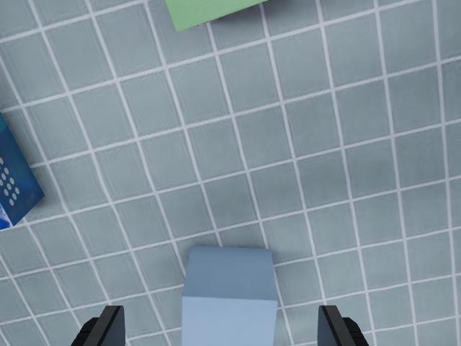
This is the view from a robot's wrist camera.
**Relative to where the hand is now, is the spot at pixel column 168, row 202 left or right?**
Hmm, left.

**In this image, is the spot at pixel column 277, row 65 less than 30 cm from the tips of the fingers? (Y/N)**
Y.

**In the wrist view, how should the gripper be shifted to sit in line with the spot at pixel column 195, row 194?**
The offset is 2.5 cm to the left and 1.6 cm up.

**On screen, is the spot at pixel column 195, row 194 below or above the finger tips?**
In the shot, the spot at pixel column 195, row 194 is above the finger tips.

